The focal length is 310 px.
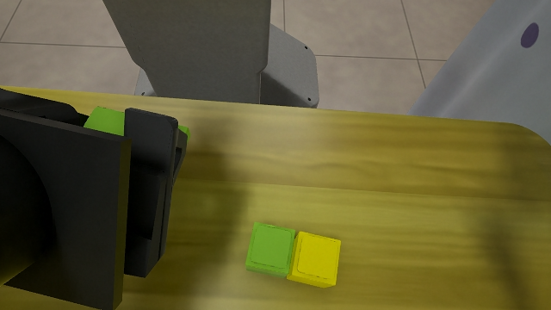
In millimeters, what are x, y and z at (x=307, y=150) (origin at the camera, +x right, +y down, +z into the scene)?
(32, -5, 303)

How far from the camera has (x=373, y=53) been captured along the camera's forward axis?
4.534 feet

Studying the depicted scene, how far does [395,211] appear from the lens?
11.07 inches

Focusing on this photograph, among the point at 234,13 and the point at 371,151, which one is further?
the point at 234,13

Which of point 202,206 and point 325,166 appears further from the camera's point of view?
point 325,166

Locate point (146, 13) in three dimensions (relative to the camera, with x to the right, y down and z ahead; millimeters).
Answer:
(-144, -158, 342)

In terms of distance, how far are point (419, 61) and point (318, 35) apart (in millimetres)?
472

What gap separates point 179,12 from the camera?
1.120 feet

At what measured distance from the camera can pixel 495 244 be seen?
0.897 ft

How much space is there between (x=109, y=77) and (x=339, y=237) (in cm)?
127.0

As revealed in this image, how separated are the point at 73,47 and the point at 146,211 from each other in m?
1.492

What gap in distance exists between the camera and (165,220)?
132 millimetres

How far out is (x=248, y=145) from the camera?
11.86 inches

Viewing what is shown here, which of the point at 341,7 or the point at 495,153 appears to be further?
the point at 341,7

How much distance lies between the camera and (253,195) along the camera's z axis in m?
0.279

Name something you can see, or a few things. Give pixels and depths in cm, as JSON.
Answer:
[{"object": "light green square brick", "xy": [275, 246], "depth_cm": 21.9}, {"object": "yellow square brick", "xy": [304, 265], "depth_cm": 21.4}]

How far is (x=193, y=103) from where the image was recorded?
12.55 inches

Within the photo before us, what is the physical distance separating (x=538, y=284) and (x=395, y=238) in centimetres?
12.4
